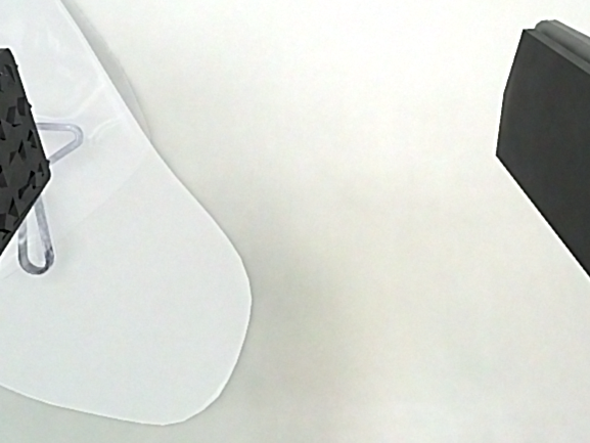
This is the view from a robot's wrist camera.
The actual distance between the spot at pixel (268, 61) and the spot at pixel (378, 424) is close to 17 centimeters.
The z-distance from the camera to the spot at pixel (378, 424) is 25 centimeters.
Of the spot at pixel (260, 341) and the spot at pixel (268, 61), the one sitting further away is the spot at pixel (260, 341).
As the crow flies, the spot at pixel (260, 341) to the spot at pixel (410, 146) is 11 centimeters.
The spot at pixel (527, 377) lies at roughly 24 centimeters from the camera.
